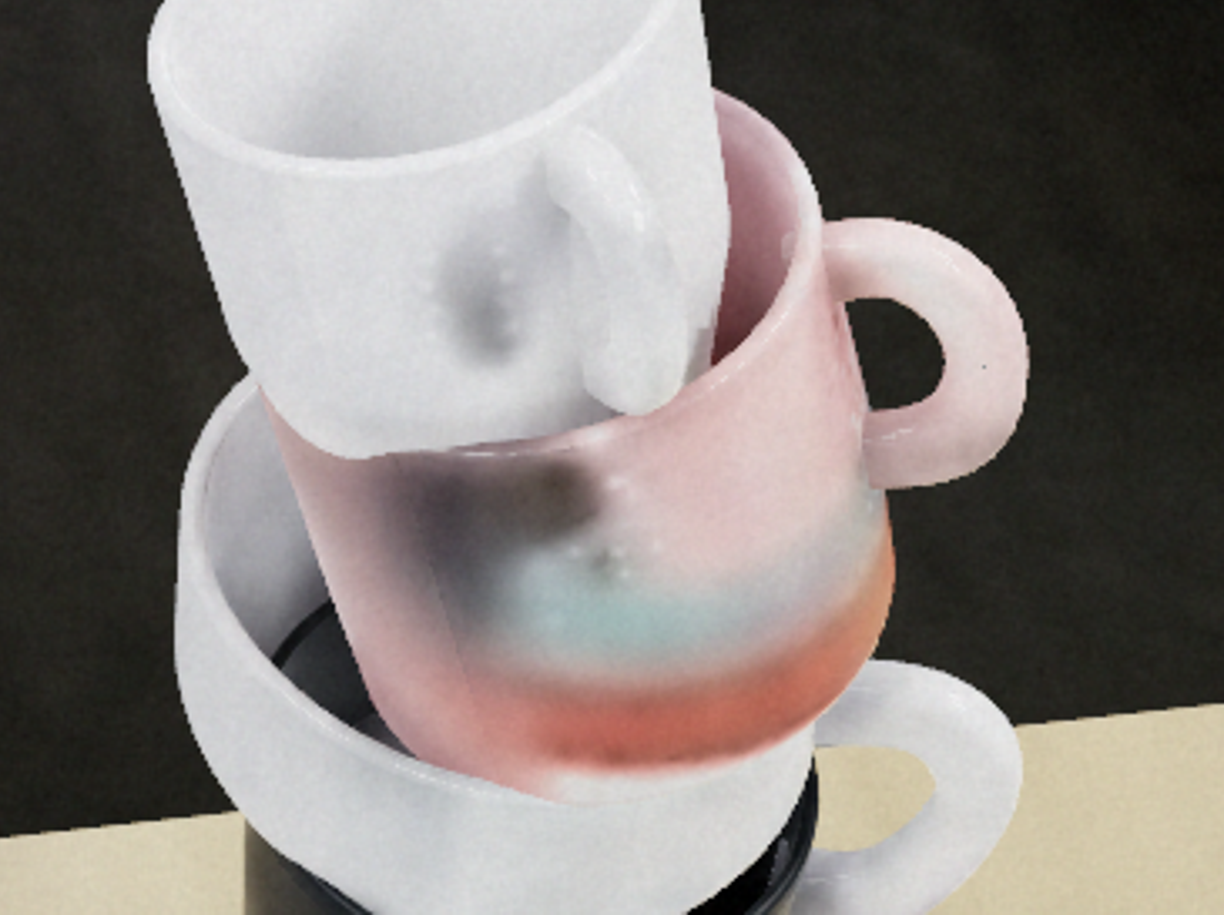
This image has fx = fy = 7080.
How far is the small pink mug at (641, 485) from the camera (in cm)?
85.9
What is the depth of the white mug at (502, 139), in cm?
82.0
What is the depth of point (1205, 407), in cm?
254.0
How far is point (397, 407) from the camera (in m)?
0.804
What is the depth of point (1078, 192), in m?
2.614
